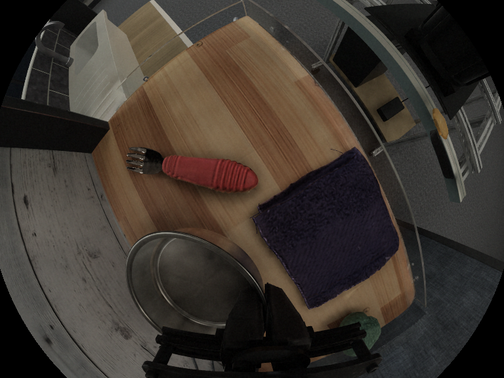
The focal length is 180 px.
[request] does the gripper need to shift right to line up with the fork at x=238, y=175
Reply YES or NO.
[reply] NO
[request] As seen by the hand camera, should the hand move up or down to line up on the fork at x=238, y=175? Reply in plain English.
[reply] To line up on the fork at x=238, y=175, the camera view shows the gripper should go up.
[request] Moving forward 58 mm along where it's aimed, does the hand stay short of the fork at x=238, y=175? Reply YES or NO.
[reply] NO
